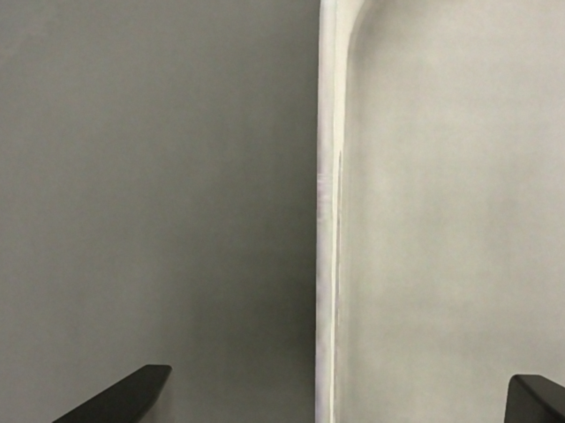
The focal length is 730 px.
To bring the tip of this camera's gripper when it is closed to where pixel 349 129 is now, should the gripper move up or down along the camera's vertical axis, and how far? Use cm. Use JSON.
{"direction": "up", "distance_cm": 5.2}

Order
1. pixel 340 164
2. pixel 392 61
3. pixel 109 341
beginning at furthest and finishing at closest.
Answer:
pixel 109 341 > pixel 392 61 > pixel 340 164

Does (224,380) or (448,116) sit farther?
(224,380)

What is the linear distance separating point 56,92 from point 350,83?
8.5 centimetres

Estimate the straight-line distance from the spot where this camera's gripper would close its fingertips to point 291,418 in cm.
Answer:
12.6

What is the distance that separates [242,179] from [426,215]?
0.06 m

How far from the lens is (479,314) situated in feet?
0.71

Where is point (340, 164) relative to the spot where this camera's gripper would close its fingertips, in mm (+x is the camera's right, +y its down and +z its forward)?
(4, -39, 54)

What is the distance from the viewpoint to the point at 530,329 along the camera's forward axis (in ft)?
0.72

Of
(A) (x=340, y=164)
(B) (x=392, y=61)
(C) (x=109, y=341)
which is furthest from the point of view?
(C) (x=109, y=341)

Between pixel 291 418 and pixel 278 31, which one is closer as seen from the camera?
pixel 278 31

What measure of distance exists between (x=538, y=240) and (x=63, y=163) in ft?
0.46

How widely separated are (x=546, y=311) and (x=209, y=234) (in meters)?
0.10

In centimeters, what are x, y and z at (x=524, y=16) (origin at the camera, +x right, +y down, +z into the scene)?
(6.6, -5.4, 20.1)

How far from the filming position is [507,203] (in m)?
0.21

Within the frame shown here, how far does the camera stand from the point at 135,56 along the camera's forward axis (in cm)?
20.9

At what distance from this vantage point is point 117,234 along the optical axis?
22.0cm

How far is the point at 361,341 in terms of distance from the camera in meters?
0.22

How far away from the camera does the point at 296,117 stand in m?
0.21

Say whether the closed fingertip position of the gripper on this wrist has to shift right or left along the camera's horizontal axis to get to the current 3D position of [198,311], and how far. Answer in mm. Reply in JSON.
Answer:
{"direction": "left", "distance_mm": 34}

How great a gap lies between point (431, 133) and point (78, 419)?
148mm

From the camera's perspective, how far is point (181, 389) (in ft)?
0.75

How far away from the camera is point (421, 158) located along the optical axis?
0.686 ft

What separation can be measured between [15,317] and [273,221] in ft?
0.28

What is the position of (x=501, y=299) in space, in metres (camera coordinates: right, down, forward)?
(0.065, 0.026, 0.217)

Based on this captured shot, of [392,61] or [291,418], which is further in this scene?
[291,418]

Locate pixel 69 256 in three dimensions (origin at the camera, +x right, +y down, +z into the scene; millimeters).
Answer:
(-65, 14, 221)
